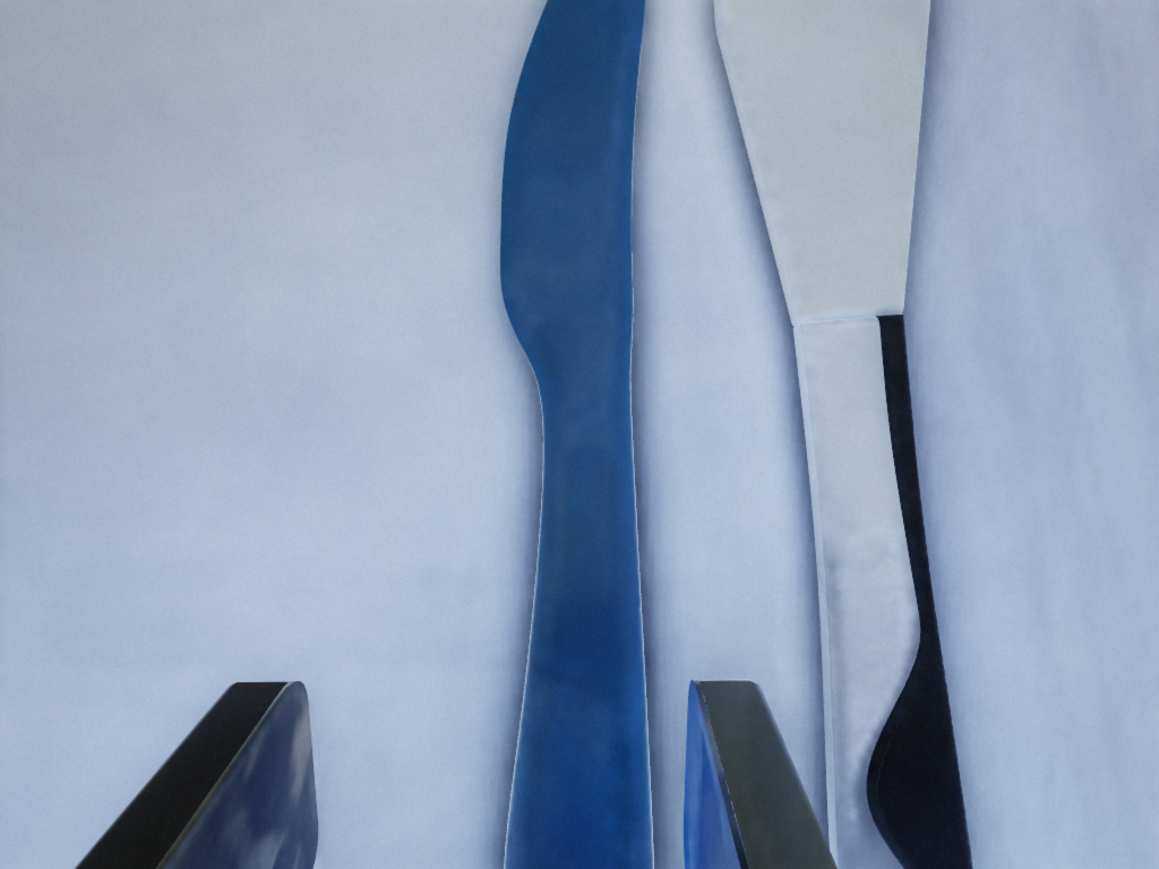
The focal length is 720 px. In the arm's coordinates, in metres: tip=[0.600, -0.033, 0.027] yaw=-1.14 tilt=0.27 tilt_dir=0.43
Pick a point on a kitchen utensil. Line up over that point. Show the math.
Kitchen utensil: pixel (843, 197)
Spot straight below the gripper: (528, 655)
Offset right in the image ≈ 0.048 m
Offset up in the image ≈ 0.070 m
Image right, in the arm's axes = (cos(yaw), sin(yaw)) = (cos(-1.14), sin(-1.14)) = (0.418, -0.909)
Image up, in the arm's axes = (-sin(yaw), cos(yaw)) = (0.909, 0.418)
Move = offset right * image right + offset up * image up = 0.048 * (0.418, -0.909) + 0.070 * (0.909, 0.418) = (0.084, -0.014) m
Goal = tip + move = (0.600, -0.033) + (0.084, -0.014) = (0.684, -0.047) m
Distance to move = sqrt(0.084^2 + (-0.014)^2) = 0.085 m
Lined up before the move (within 0.02 m)? 0.085 >= 0.02, so no
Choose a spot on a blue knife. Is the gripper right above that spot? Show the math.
Blue knife: pixel (577, 161)
Spot straight below the gripper: (528, 655)
Offset right in the image ≈ 0.008 m
Offset up in the image ≈ 0.079 m
Image right, in the arm's axes = (cos(yaw), sin(yaw)) = (cos(-1.14), sin(-1.14)) = (0.418, -0.909)
Image up, in the arm's axes = (-sin(yaw), cos(yaw)) = (0.909, 0.418)
Move = offset right * image right + offset up * image up = 0.008 * (0.418, -0.909) + 0.079 * (0.909, 0.418) = (0.075, 0.026) m
Goal = tip + move = (0.600, -0.033) + (0.075, 0.026) = (0.675, -0.007) m
Distance to move = sqrt(0.075^2 + 0.026^2) = 0.079 m
Lined up (within 0.02 m)? 0.079 >= 0.02, so no
